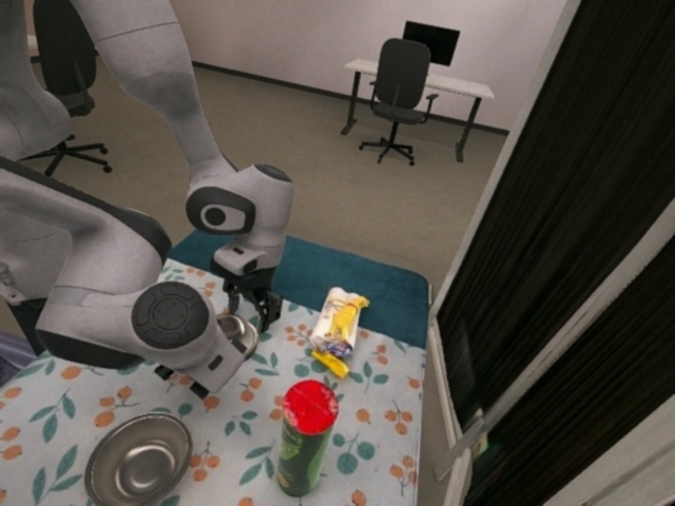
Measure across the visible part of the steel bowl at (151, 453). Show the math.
Physical size ≈ 13.3 cm
Edge pixels: (89, 458), (190, 458)
Size in the image = 190 − 89 = 101 px
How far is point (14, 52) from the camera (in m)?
0.51
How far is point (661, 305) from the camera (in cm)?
55.7
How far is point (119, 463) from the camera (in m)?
0.52
